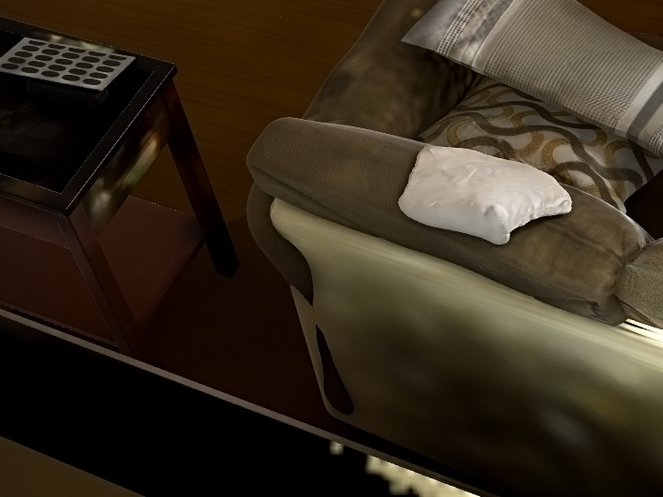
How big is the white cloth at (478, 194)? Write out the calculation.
True size ≈ 25.3 cm
Edge pixels: (409, 175), (550, 215)
Apparent size = sqrt((550 - 409)^2 + (215 - 175)^2) = 147 px
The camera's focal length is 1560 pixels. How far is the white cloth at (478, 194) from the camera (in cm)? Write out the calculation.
Depth = focal length * true size / apparent size = 1560 * 25.3 / 147 = 268.5 cm
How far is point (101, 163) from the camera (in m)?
3.10
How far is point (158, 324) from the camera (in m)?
3.64
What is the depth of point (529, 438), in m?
2.91
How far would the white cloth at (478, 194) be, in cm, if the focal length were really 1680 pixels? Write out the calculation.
Depth = focal length * true size / apparent size = 1680 * 25.3 / 147 = 289.1 cm
